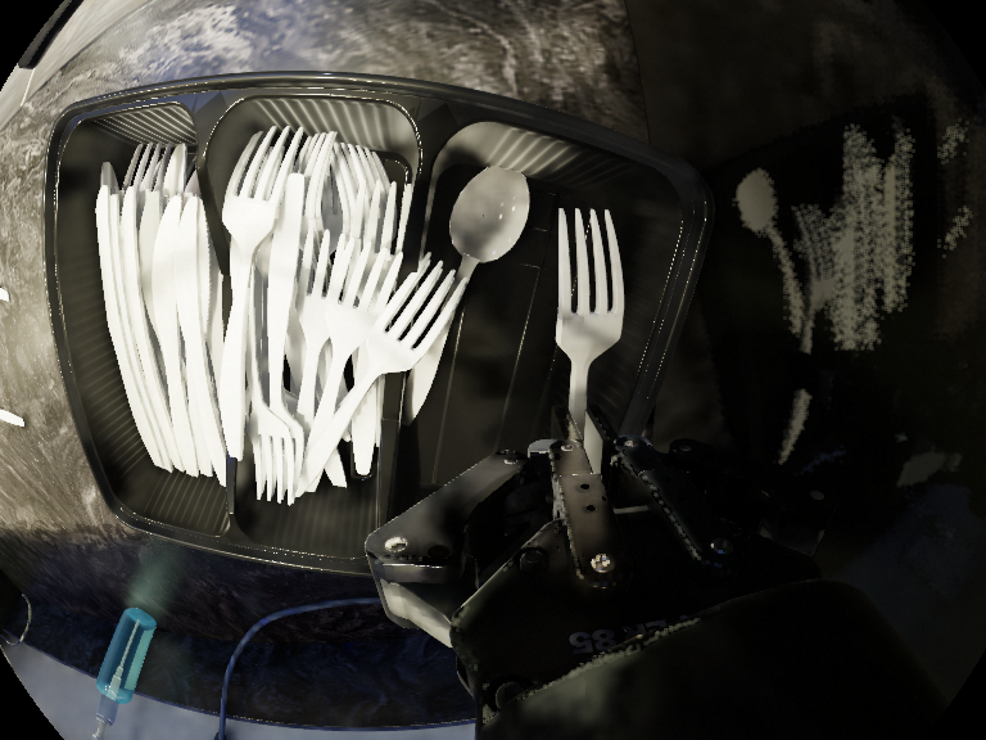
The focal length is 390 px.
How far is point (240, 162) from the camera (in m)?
0.120
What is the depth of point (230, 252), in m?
0.139
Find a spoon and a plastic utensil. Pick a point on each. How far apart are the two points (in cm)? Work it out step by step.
Spoon: at (465, 222), depth ≈ 18.4 cm
Plastic utensil: at (283, 237), depth ≈ 13.9 cm
Difference across the image ≈ 7.5 cm
Depth difference = 18.4 - 13.9 = 4.5 cm
Total distance = √(difference across the image² + depth difference²) = √(7.5² + 4.5²) = 8.7 cm
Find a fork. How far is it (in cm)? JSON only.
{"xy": [606, 326], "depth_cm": 13.3}
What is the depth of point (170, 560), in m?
0.259
